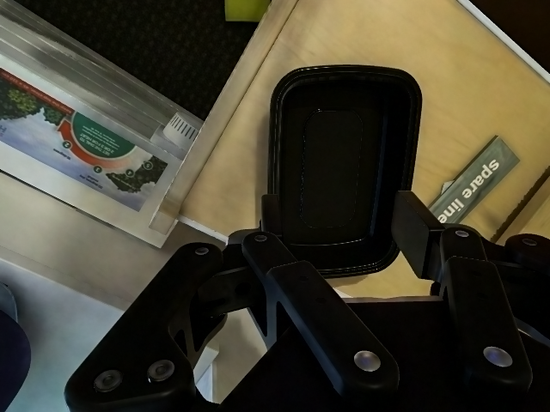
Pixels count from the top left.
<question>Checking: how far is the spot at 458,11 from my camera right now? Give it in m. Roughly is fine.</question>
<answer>Approximately 0.39 m.</answer>
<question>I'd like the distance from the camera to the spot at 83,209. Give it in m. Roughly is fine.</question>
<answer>Approximately 0.49 m.</answer>
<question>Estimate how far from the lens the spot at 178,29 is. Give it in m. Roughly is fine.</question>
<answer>Approximately 0.98 m.</answer>
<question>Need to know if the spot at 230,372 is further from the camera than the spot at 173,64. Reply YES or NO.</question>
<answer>NO.</answer>
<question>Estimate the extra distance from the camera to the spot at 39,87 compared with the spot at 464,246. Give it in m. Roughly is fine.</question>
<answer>Approximately 0.32 m.</answer>
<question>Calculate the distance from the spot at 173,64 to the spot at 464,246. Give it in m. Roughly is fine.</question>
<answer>Approximately 1.02 m.</answer>
